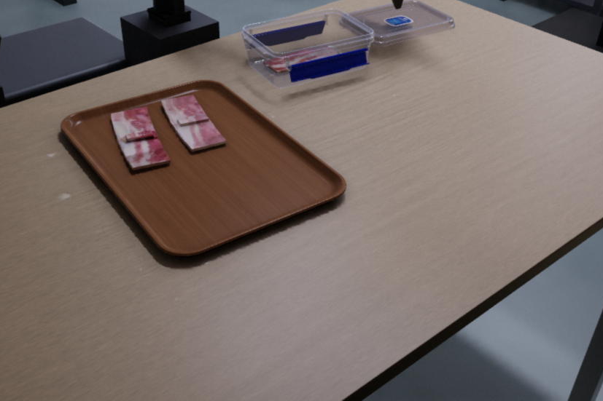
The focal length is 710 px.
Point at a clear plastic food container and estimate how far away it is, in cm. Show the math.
Location: (270, 54)
Opposite edges: (248, 59), (374, 35)
Size in pixels = sqrt((374 - 248)^2 + (59 - 35)^2) = 128 px
Real size: about 22.3 cm
Distance = focal length * real size / size in pixels = 710 * 22.3 / 128 = 123.7 cm
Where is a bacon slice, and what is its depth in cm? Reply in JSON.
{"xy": [138, 149], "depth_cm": 100.5}
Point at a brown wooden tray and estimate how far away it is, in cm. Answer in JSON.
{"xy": [232, 195], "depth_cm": 93.4}
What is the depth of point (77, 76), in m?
1.407
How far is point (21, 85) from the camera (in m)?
1.355
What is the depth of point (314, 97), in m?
1.172
